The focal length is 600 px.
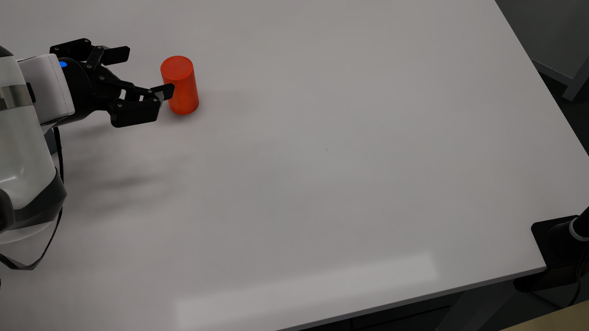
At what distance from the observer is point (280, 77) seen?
93.2 cm

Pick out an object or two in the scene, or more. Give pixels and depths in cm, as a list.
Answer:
- orange cylinder [179, 64]: 83.5 cm

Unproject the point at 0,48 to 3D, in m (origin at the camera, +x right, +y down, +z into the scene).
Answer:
(-0.256, -0.102, 0.520)

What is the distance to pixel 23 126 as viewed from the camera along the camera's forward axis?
51.6cm

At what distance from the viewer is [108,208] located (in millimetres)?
802

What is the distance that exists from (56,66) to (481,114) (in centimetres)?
60.8

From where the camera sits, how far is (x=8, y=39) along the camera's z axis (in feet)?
3.14

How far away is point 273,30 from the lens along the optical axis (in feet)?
3.23

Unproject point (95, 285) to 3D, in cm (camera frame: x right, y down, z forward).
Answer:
(-24.8, 15.1, 74.5)

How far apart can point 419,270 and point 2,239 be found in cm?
49.1

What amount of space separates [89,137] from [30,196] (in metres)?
0.37

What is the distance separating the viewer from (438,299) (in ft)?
5.06

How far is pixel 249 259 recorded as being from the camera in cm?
77.0

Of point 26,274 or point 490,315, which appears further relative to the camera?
point 490,315

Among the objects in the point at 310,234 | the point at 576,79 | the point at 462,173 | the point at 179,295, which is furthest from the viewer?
the point at 576,79

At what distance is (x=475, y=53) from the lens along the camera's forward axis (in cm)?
97.2

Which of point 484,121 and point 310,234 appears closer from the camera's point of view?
point 310,234

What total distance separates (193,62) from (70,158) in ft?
0.79
